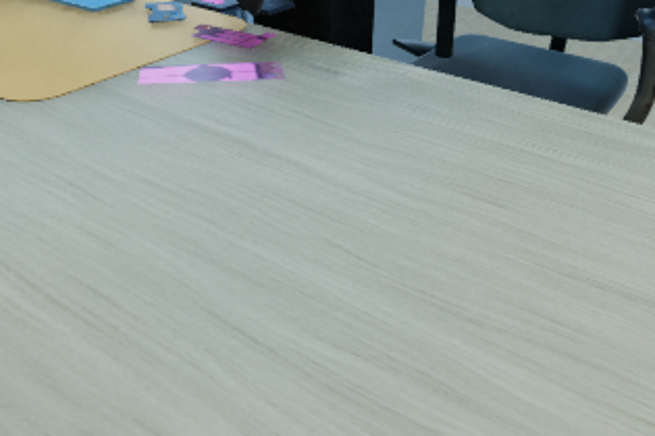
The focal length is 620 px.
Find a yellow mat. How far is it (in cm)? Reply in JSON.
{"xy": [32, 52], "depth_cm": 62.7}
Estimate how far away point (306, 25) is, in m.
1.025
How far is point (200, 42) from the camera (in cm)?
66.7
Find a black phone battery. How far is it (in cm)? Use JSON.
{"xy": [215, 5], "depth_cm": 63.7}
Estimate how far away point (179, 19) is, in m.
0.716
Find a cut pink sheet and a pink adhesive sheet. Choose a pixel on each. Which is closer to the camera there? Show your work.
Cut pink sheet: at (227, 36), depth ≈ 67.9 cm
Pink adhesive sheet: at (213, 73), depth ≈ 59.2 cm
Comparison: 59.2 < 67.9
Closer to the camera: pink adhesive sheet
